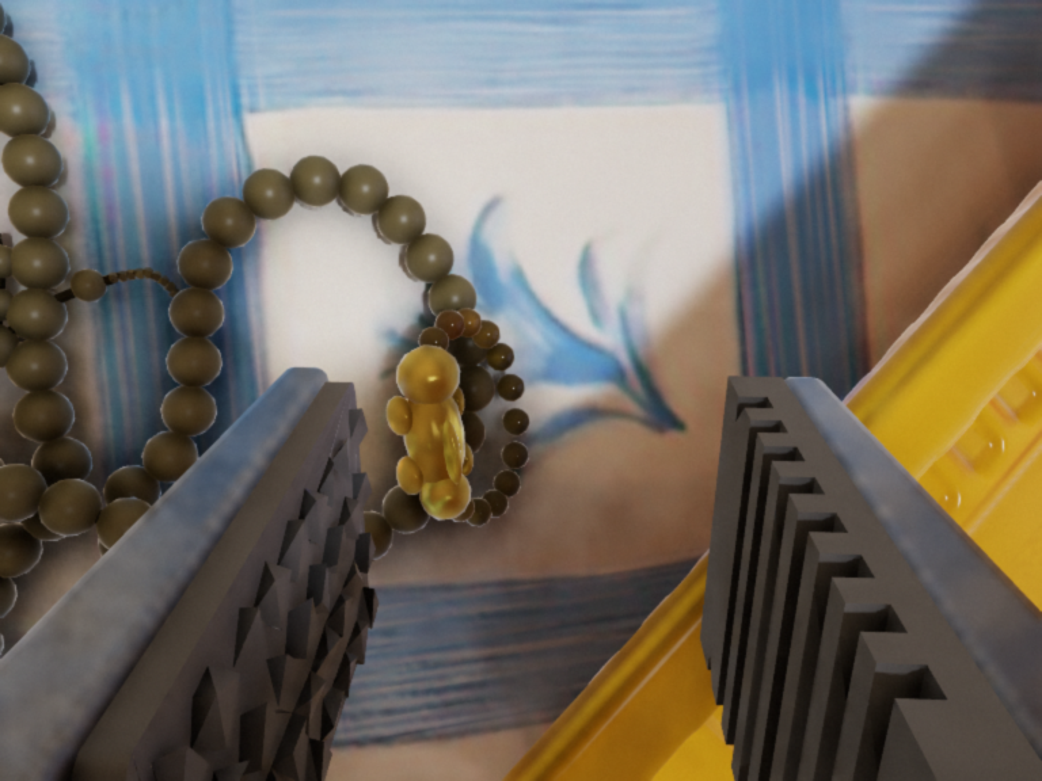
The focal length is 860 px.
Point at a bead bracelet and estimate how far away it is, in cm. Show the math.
Position in the image: (415, 419)
Edges: (446, 310), (457, 521)
Apparent size = sqrt((457 - 446)^2 + (521 - 310)^2) = 211 px
Physical size: about 3.6 cm
Distance = focal length * physical size / apparent size = 860 * 3.6 / 211 = 14.7 cm
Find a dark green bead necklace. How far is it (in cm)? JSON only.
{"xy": [30, 366], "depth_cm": 13.5}
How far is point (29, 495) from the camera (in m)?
0.128
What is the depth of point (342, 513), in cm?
6.2
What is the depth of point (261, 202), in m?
0.143
